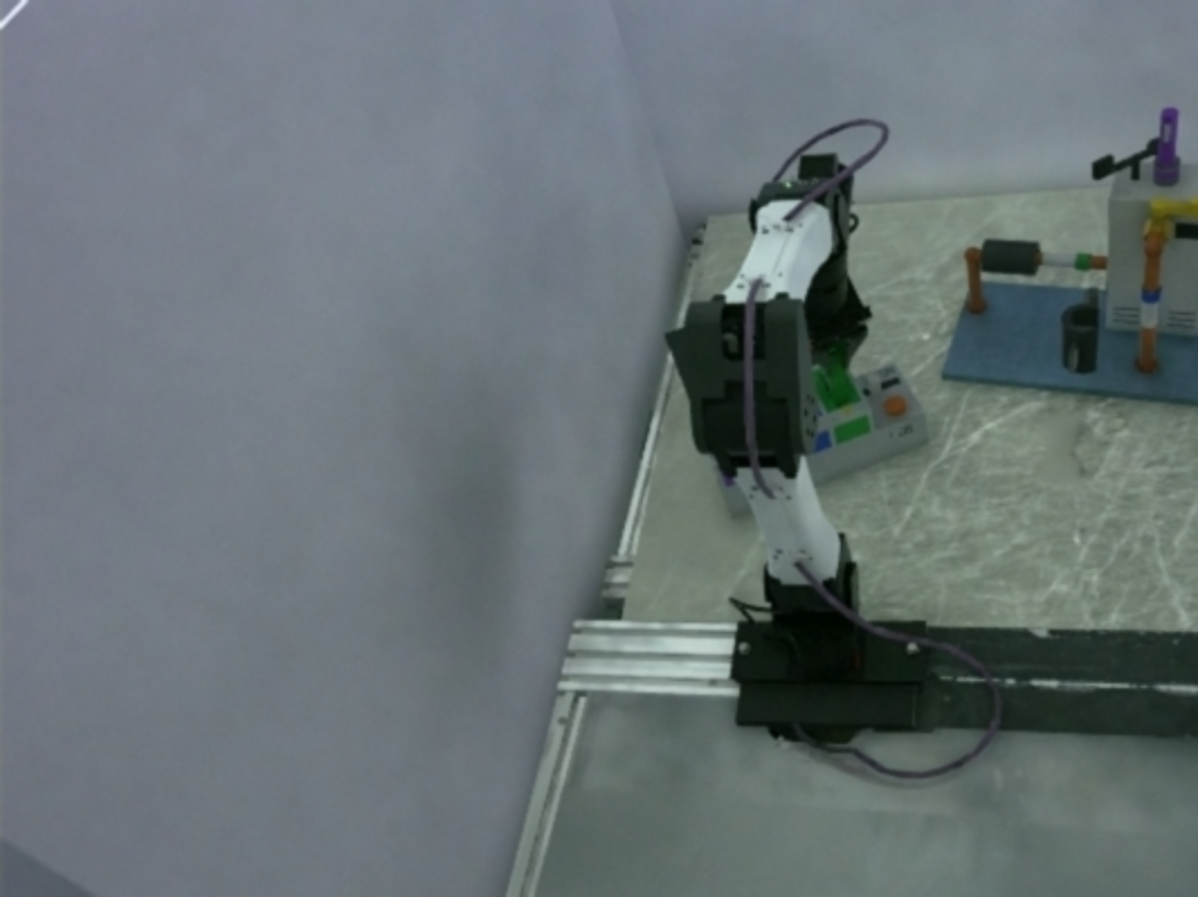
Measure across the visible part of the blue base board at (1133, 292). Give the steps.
Actual span ≈ 28.8 cm
Opposite edges: (1123, 397), (1149, 141)
Span in the image = √((1149 − 1123)² + (397 − 141)²) = 257 px
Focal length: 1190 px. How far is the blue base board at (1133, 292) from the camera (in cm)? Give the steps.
Depth = focal length × actual span / span in the image = 1190 × 28.8 / 257 = 133.4 cm
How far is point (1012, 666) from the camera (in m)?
1.196
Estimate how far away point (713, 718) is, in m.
1.233
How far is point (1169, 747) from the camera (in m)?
1.106
